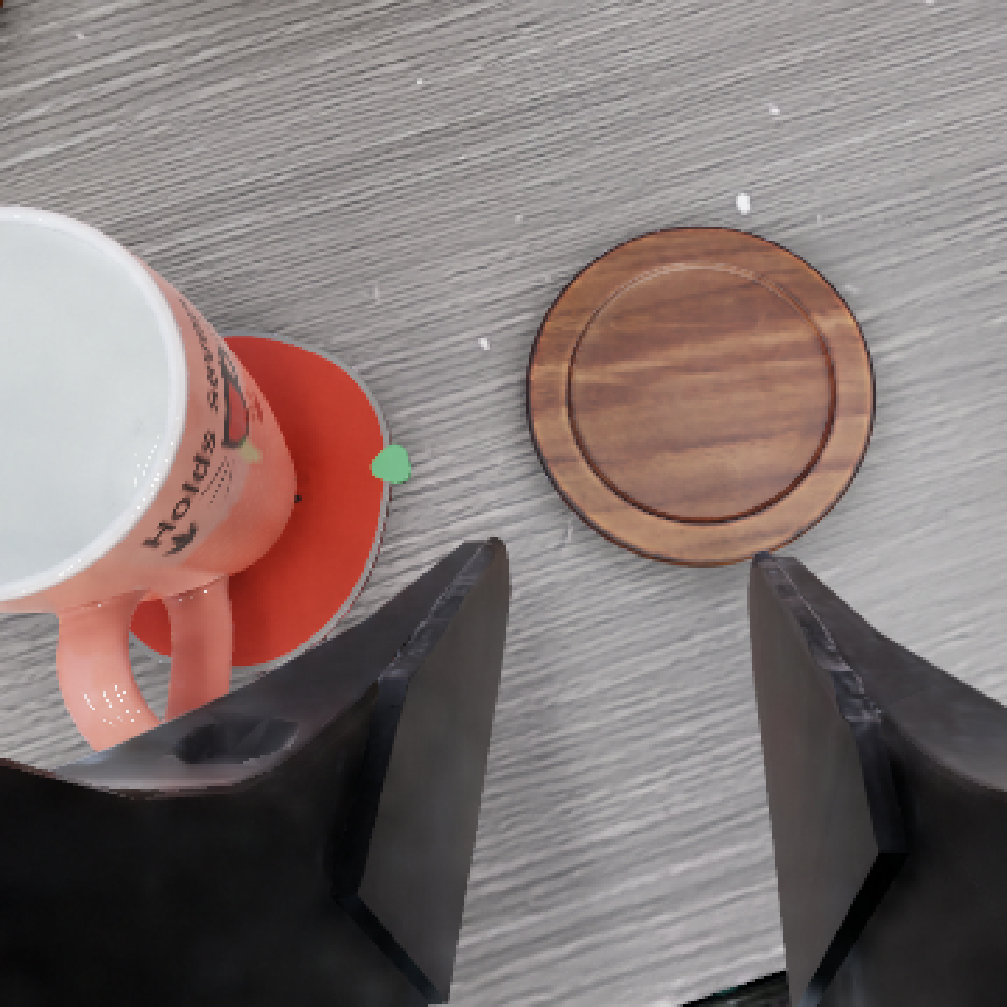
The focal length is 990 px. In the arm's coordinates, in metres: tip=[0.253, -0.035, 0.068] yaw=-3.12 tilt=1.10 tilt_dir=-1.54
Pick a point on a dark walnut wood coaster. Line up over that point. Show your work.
Dark walnut wood coaster: at (639, 398)
Going straight down, the gripper lands at: (633, 596)
Offset right in the image ≈ 0.001 m
Offset up in the image ≈ 0.050 m
Image right, in the arm's axes = (cos(yaw), sin(yaw)) = (cos(-3.12), sin(-3.12)) = (-1.000, -0.022)
Image up, in the arm's axes = (-sin(yaw), cos(yaw)) = (0.022, -1.000)
Move = offset right · image right + offset up · image up = 0.001 · (-1.000, -0.022) + 0.050 · (0.022, -1.000) = (0.000, -0.050) m
Target = tip + move = (0.253, -0.035) + (0.000, -0.050) = (0.253, -0.085) m
Length of the move = √(0.000² + (-0.050)²) = 0.050 m
Lined up to begin with (within 0.02 m)? 0.050 ≥ 0.02, so no
